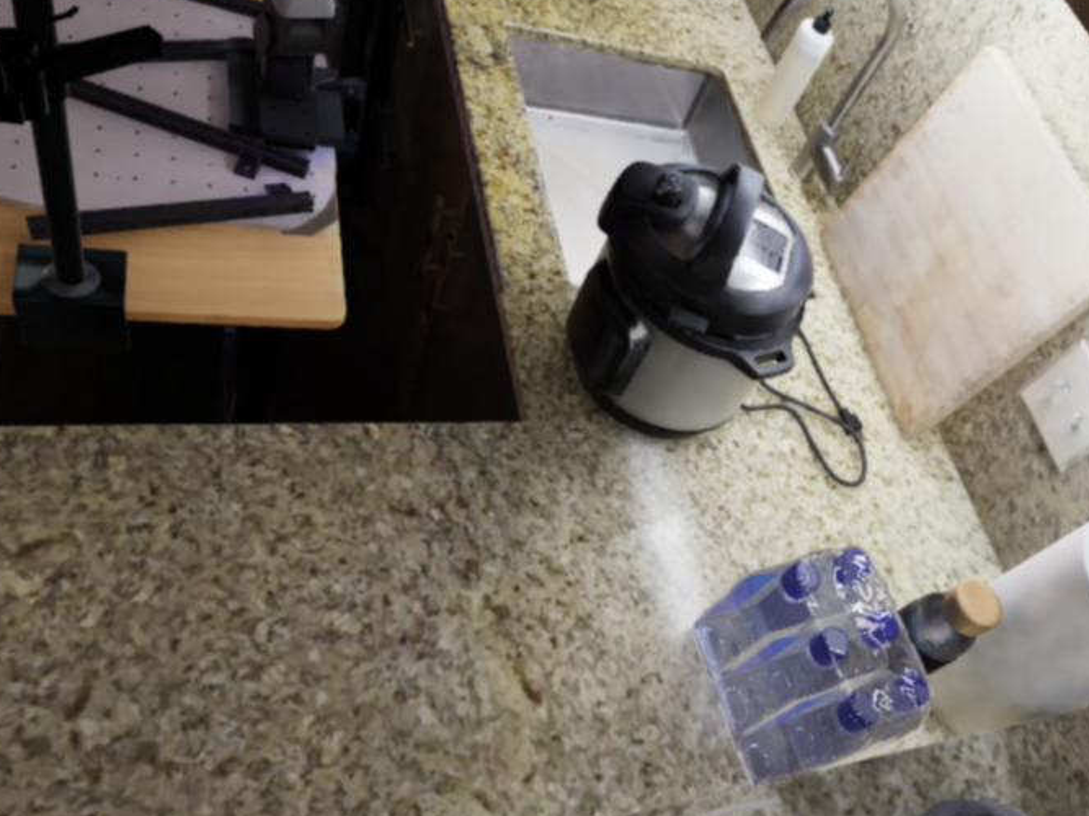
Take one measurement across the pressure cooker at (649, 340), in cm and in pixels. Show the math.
Physical size ≈ 26.0 cm
Edges: (566, 323), (790, 371)
Apparent size = √((790 - 566)² + (371 - 323)²) = 229 px
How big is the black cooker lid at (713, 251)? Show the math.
Physical size ≈ 22.5 cm
Edges: (648, 161), (771, 331)
Apparent size = √((771 - 648)² + (331 - 161)²) = 210 px
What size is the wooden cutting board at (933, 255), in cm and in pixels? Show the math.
Physical size ≈ 37.1 cm
Edges: (854, 316), (1069, 153)
Apparent size = √((1069 - 854)² + (316 - 153)²) = 270 px
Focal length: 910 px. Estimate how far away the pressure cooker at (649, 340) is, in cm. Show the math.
Distance from the camera = focal length × physical size / apparent size = 910 × 26.0 / 229 = 103.3 cm
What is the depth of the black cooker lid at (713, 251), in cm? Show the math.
Distance from the camera = focal length × physical size / apparent size = 910 × 22.5 / 210 = 97.5 cm
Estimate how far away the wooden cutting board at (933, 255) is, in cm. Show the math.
Distance from the camera = focal length × physical size / apparent size = 910 × 37.1 / 270 = 125.0 cm
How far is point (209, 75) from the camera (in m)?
1.22
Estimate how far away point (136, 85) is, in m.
1.16
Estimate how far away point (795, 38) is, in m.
1.45
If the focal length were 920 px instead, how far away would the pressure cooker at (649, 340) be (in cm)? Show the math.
Distance from the camera = focal length × physical size / apparent size = 920 × 26.0 / 229 = 104.5 cm
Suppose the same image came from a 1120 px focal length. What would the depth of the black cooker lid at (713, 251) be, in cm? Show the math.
Distance from the camera = focal length × physical size / apparent size = 1120 × 22.5 / 210 = 120.0 cm
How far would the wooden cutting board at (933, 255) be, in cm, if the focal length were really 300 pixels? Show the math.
Distance from the camera = focal length × physical size / apparent size = 300 × 37.1 / 270 = 41.2 cm
